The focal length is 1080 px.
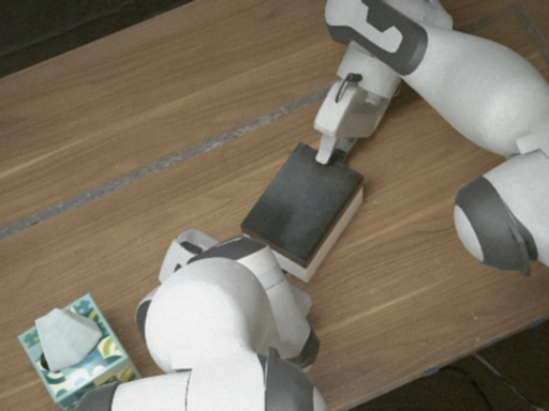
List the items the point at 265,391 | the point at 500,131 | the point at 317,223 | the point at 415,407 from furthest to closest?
the point at 415,407, the point at 317,223, the point at 500,131, the point at 265,391

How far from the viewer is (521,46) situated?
1.736 meters

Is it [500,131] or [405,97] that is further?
[405,97]

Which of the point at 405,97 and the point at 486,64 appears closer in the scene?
the point at 486,64

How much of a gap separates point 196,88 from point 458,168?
1.441 ft

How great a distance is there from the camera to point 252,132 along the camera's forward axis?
1.704 m

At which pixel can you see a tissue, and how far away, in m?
[62, 331], 1.399 m

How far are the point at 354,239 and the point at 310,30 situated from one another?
381 mm

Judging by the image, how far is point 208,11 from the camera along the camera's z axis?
5.930 ft

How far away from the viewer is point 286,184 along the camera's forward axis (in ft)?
5.148

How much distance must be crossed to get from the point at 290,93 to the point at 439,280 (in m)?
0.392

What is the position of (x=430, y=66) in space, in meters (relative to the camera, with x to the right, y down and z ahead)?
(0.180, -0.160, 1.244)

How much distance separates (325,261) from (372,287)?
0.081m

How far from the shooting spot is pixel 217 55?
177.0cm

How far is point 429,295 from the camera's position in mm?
1569

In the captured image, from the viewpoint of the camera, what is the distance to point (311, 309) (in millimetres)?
1573

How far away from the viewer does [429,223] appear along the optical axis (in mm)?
1618

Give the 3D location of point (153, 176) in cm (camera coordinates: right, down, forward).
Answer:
(-18.9, -4.6, 168.4)
